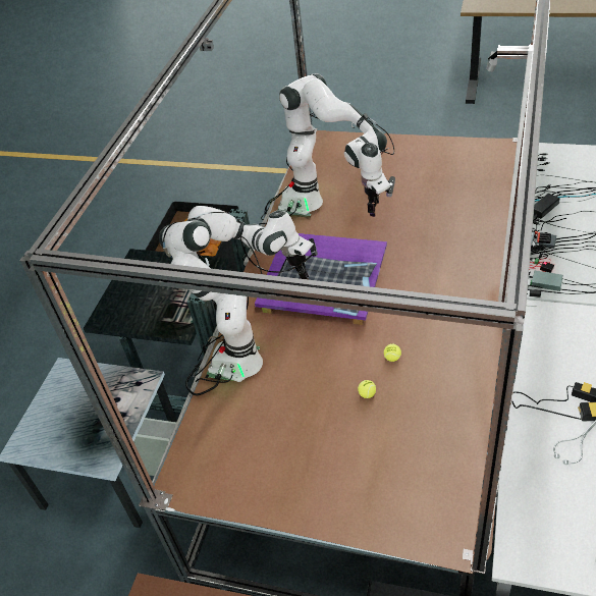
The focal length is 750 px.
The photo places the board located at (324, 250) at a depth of 3.38 m.
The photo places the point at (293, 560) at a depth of 3.23 m.
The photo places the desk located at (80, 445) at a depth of 3.21 m.
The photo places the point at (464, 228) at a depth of 3.49 m.
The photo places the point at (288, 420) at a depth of 2.82 m.
